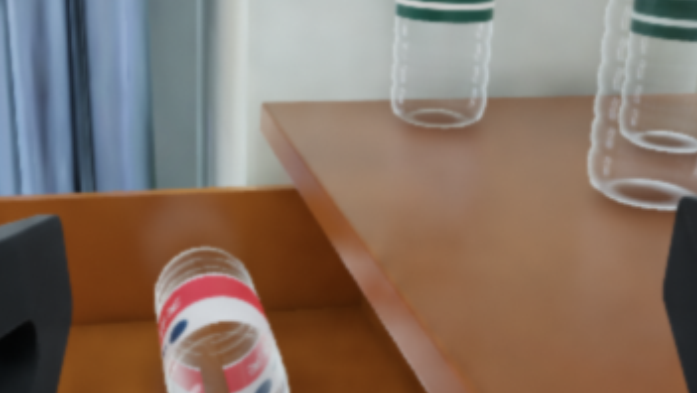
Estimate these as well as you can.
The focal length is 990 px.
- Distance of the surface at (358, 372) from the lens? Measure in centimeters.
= 61
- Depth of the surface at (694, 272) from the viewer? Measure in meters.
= 0.11
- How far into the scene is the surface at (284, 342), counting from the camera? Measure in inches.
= 25
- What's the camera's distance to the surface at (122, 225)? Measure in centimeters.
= 64
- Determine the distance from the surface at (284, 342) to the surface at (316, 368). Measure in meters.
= 0.04
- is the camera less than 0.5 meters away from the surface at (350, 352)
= No
